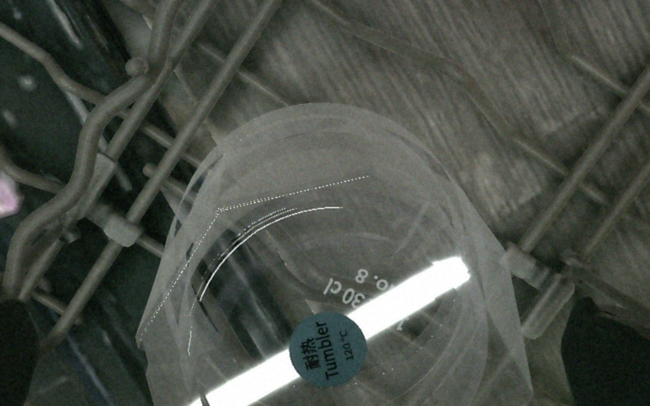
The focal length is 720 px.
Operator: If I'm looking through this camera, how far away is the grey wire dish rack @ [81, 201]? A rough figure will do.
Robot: 20 cm
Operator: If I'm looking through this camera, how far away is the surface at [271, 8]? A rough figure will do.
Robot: 20 cm
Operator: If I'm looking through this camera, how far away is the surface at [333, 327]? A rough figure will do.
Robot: 12 cm
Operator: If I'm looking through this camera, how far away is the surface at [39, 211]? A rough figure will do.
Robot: 15 cm
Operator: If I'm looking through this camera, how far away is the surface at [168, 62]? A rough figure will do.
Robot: 19 cm
